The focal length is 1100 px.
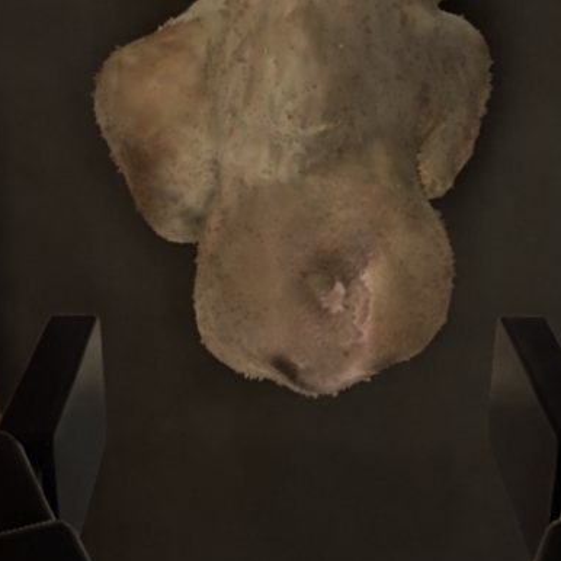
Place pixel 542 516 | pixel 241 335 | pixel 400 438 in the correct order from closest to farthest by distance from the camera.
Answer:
pixel 542 516 → pixel 241 335 → pixel 400 438

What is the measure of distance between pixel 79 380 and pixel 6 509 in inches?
1.46

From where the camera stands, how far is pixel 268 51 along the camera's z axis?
0.228 meters

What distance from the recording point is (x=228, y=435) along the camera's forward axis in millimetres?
357

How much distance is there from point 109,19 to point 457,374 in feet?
0.492

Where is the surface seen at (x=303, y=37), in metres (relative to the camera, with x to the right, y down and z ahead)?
(0.005, -0.050, 0.223)

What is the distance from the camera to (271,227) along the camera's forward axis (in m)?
0.250

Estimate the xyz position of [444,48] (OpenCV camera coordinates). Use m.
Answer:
(0.039, -0.055, 0.261)

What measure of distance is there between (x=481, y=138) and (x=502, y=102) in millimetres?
12

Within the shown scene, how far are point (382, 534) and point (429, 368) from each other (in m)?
0.064

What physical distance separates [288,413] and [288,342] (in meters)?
0.099

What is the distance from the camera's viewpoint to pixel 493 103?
30.9cm

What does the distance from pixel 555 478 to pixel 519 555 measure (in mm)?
255

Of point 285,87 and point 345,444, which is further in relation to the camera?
point 345,444

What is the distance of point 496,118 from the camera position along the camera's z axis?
311 mm

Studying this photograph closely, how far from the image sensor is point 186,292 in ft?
1.106

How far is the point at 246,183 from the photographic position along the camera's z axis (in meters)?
0.252

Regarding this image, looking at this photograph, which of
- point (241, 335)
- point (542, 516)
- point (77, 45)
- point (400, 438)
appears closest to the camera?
point (542, 516)

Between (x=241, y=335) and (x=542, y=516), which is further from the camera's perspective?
(x=241, y=335)

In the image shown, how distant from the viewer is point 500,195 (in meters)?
0.320

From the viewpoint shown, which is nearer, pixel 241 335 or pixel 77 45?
pixel 241 335

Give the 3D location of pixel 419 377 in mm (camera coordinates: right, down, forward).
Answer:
(44, 30, 345)

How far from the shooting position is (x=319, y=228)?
24.7cm
